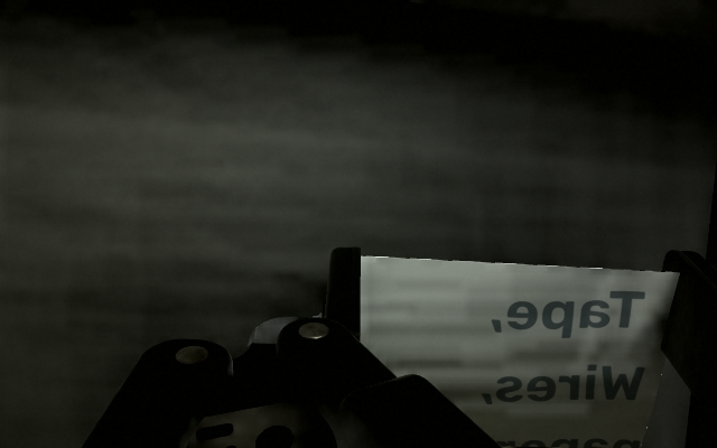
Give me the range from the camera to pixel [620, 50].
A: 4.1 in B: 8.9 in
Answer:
B: 8.9 in
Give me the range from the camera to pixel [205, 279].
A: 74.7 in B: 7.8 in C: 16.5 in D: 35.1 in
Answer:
B: 7.8 in
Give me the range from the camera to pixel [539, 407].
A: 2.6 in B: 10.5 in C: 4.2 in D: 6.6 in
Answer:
D: 6.6 in
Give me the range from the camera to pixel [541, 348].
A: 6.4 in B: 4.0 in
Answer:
A: 6.4 in
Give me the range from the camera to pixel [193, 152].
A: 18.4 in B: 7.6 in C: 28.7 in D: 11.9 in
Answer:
B: 7.6 in
